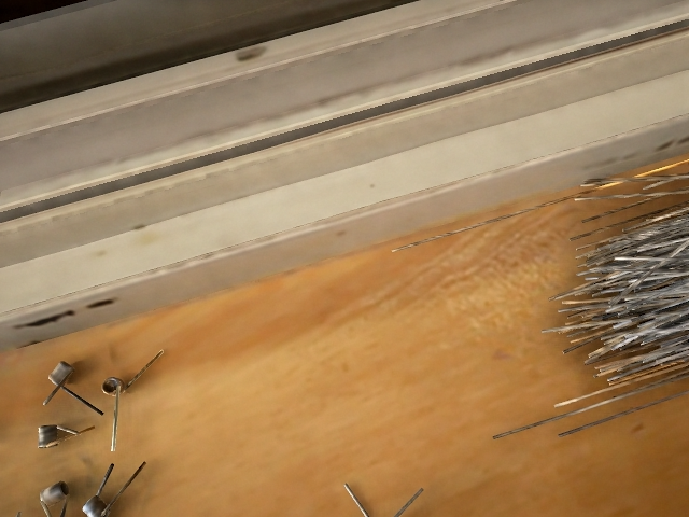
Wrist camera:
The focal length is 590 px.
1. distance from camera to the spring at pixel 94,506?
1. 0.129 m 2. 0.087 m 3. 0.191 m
1.
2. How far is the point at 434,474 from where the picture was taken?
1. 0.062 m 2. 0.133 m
2.
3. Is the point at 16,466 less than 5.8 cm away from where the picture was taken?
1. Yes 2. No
2.
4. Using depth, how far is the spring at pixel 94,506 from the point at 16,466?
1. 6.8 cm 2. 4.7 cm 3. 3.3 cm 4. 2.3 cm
4.
